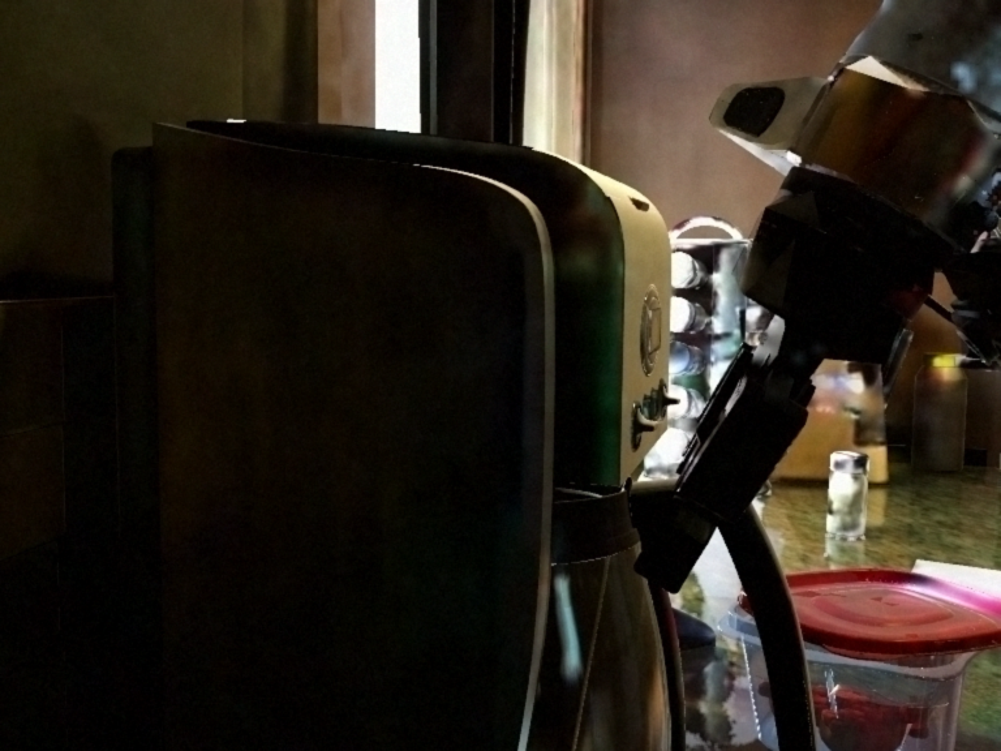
the small container @ (849, 471) grip opening:
0.04 metres
the small container @ (849, 471) length:
0.10 metres
